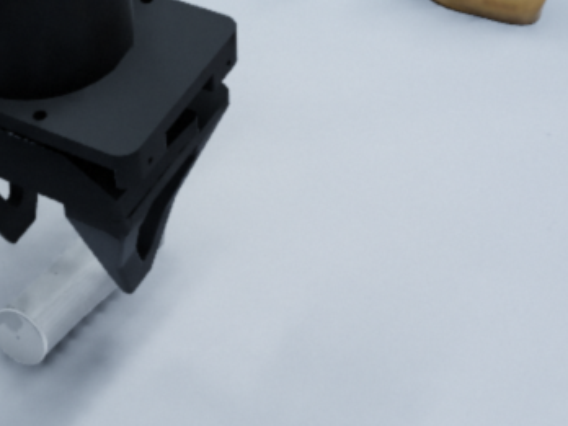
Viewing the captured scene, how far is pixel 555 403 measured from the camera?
419mm

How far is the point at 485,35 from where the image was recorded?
2.161ft

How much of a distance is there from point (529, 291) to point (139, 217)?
19.8cm

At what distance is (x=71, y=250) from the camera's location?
422 mm

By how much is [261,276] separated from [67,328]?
87 mm

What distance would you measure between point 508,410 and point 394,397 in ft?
0.129

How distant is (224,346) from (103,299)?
0.050 meters

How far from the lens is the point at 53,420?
380 mm

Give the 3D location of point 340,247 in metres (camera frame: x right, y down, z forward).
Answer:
(0.023, 0.014, 0.479)

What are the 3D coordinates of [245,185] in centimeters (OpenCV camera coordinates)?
(-1.7, -1.2, 50.8)

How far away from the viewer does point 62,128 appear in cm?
31.0

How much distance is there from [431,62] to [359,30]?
0.048m

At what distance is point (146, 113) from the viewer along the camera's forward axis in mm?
314

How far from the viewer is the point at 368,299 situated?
453 mm

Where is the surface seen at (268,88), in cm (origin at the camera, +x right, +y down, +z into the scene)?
(-0.8, -6.2, 58.0)

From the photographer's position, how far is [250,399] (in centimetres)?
40.1

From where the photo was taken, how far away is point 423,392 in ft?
1.361
